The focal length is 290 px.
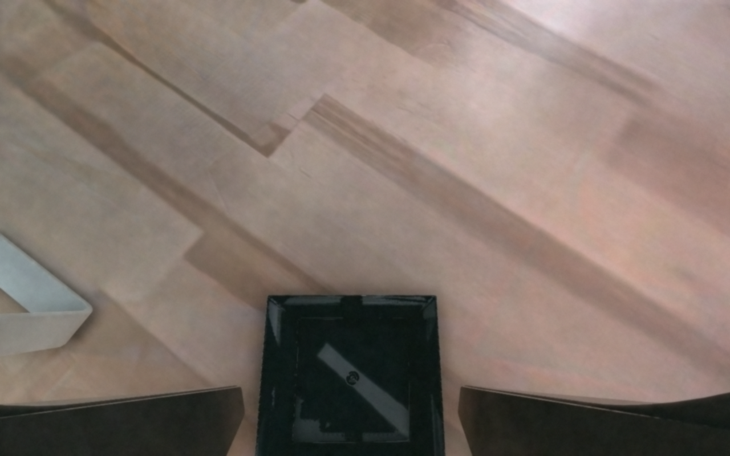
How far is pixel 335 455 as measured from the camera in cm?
10.1

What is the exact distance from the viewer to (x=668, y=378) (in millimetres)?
114

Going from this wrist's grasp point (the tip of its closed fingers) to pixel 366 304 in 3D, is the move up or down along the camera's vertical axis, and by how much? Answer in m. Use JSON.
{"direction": "up", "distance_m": 0.029}

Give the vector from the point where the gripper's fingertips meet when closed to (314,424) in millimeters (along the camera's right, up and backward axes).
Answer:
(-14, -16, -10)

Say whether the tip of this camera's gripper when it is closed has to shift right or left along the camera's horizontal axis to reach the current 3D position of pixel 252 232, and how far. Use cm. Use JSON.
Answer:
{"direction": "left", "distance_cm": 4.5}

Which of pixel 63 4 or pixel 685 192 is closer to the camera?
pixel 685 192

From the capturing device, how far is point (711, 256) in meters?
0.126

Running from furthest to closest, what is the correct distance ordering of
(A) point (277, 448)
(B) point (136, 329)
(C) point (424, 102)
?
(C) point (424, 102) > (B) point (136, 329) > (A) point (277, 448)

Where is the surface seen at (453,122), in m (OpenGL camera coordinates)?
(0.043, 0.051, -0.141)

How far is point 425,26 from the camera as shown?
0.154 metres

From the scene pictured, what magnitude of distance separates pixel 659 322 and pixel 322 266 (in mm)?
141

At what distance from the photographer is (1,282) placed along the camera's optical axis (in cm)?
12.0

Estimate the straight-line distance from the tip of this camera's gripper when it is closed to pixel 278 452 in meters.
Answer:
0.031

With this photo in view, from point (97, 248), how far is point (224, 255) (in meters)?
0.056

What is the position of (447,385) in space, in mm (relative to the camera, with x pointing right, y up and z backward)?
(32, -61, -114)

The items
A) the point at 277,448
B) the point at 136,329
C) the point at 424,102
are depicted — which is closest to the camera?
the point at 277,448

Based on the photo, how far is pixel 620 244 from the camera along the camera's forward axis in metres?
0.127

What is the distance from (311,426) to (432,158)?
12.1 cm

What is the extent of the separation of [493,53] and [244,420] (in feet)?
0.662

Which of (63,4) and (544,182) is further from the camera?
(63,4)

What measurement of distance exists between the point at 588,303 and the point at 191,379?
0.163 metres

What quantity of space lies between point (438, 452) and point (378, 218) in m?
0.087

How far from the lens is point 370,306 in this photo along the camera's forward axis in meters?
0.107

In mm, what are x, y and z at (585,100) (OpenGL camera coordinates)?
(109, 63, -144)

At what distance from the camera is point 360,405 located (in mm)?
109

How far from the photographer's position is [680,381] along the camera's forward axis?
11.4 centimetres
